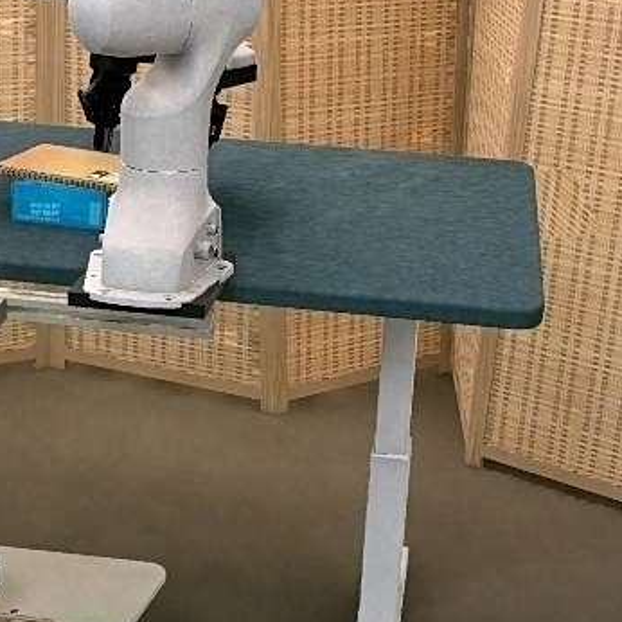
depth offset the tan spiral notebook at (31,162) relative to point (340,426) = -1.1 meters
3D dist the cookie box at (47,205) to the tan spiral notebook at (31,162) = 0.1 meters
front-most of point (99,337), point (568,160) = Point (568,160)
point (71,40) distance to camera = 3.3 meters
